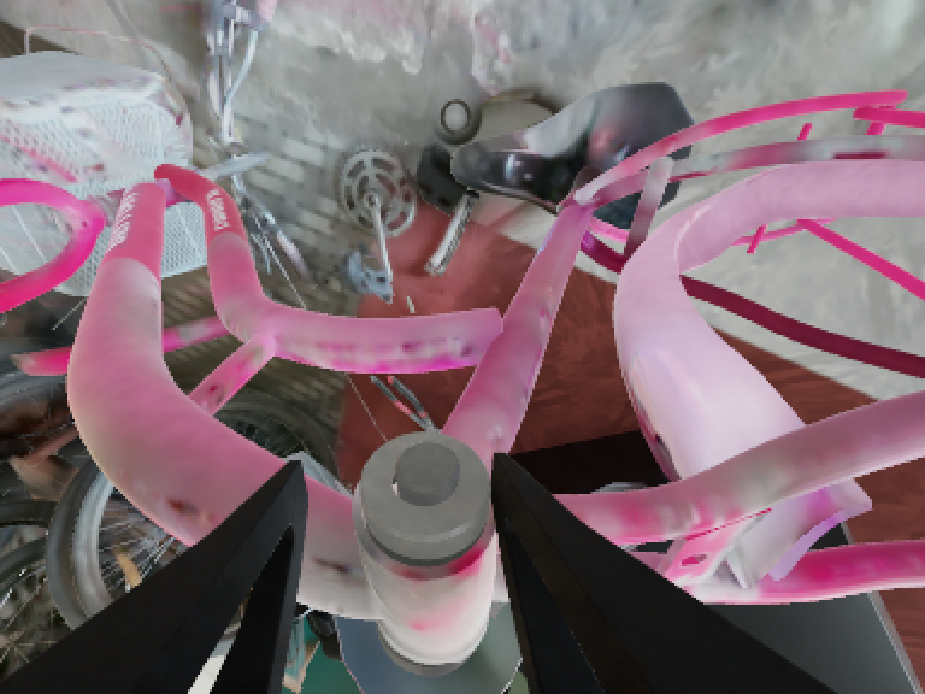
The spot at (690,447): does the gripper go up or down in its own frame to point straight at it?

Down.

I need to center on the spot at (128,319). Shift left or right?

Left.

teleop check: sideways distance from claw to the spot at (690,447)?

102 mm right.

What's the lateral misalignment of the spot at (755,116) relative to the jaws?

294 mm right.

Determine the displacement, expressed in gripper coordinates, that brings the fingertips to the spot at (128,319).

144 mm left / 18 mm down / 134 mm forward.

